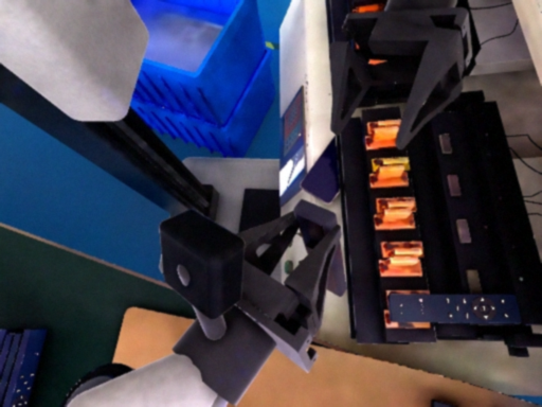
The camera is separated from the blue crate at column 204, row 102 by 1013 mm.
The camera is separated from the dark blue remote at column 505, row 306 by 389 mm.
The camera is separated from the point at column 426, row 157 by 522 mm.
The camera is separated from the point at column 205, row 36 by 1148 mm.
The camera is separated from the point at column 400, row 192 by 492 mm.
